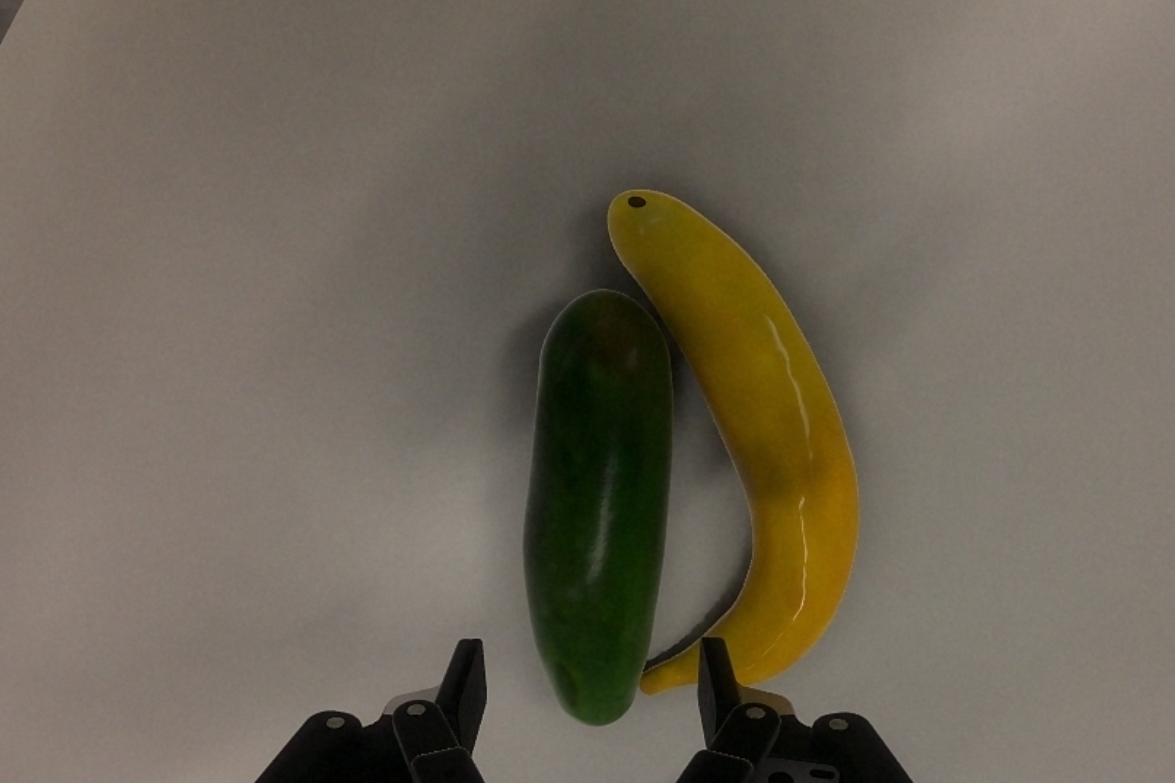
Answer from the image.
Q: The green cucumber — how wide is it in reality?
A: 5 cm
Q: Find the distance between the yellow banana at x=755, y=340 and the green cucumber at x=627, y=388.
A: 4 cm
